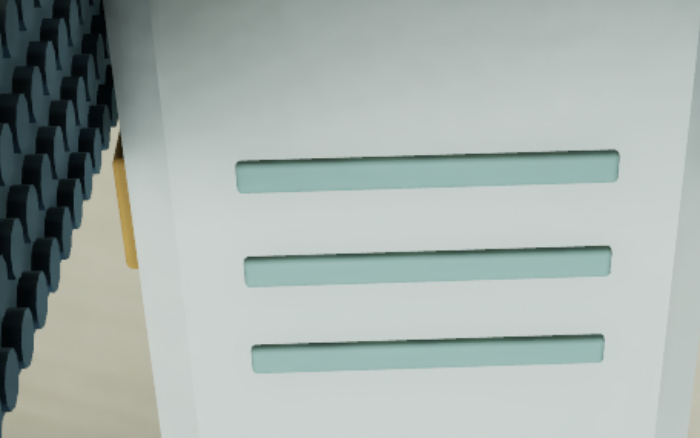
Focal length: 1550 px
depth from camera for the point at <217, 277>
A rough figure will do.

4 inches.

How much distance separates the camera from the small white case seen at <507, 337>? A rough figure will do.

4 inches.

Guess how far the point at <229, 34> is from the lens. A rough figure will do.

4 inches.

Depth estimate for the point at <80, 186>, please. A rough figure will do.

4 inches.

